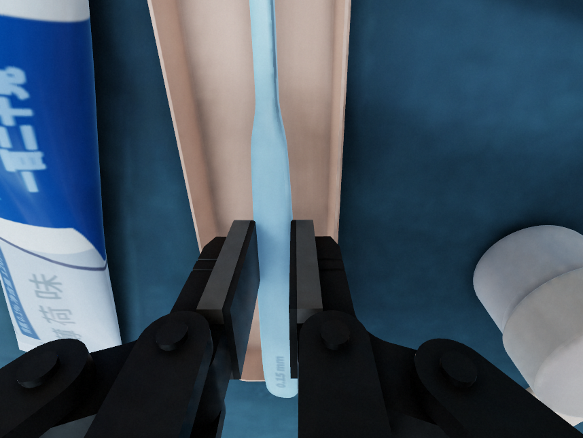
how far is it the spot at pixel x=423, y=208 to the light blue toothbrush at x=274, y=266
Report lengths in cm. 6.6 cm
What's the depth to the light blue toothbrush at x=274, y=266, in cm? 9.3 cm
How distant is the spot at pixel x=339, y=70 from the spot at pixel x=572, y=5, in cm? 7.4 cm
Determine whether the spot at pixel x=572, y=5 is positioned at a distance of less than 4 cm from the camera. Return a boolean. false
